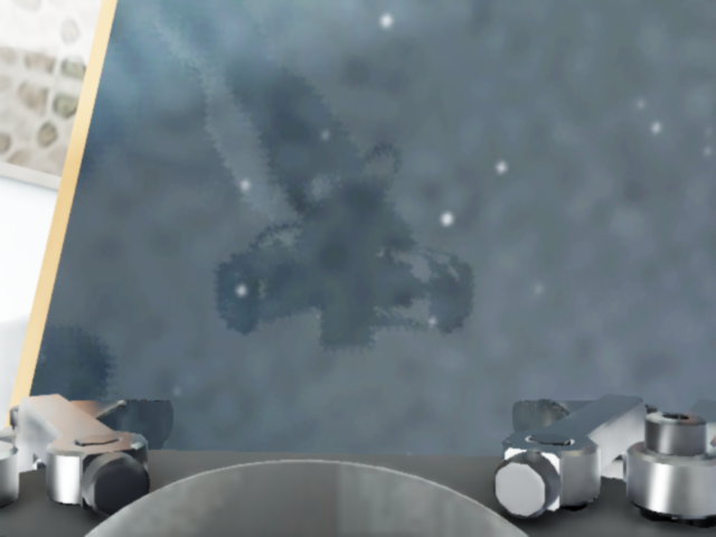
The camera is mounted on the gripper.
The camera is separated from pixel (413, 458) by 0.10 m.
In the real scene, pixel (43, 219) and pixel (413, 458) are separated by 0.71 m, point to point.
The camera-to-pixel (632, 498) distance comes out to 0.08 m.
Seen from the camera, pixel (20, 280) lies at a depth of 0.74 m.
